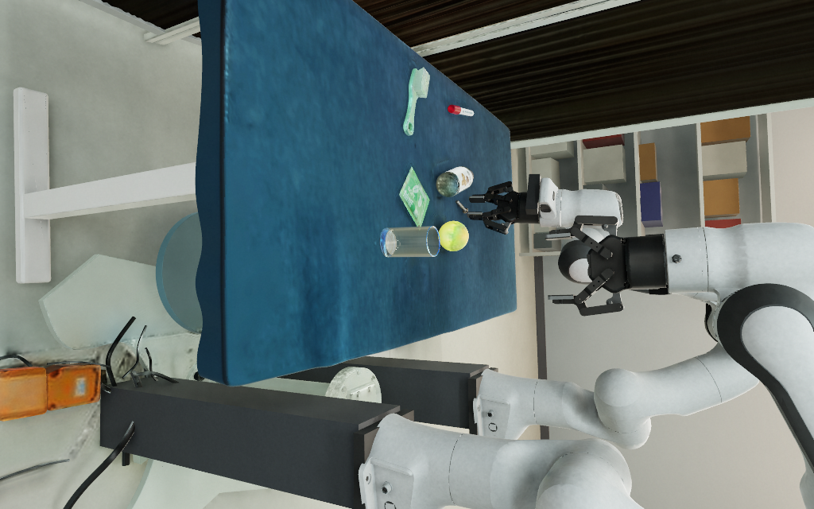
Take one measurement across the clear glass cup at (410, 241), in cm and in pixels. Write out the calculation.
Actual size ≈ 11.1 cm
Edges: (379, 242), (440, 241)
Size in the image = √((440 − 379)² + (242 − 241)²) = 61 px
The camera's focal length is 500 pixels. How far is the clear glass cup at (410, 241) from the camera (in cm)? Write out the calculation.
Depth = focal length × actual size ÷ size in the image = 500 × 11.1 ÷ 61 = 91.0 cm
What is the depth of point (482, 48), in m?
1.535
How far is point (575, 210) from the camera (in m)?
1.119
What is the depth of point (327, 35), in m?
0.801
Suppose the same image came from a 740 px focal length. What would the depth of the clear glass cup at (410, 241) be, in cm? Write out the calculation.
Depth = focal length × actual size ÷ size in the image = 740 × 11.1 ÷ 61 = 134.7 cm
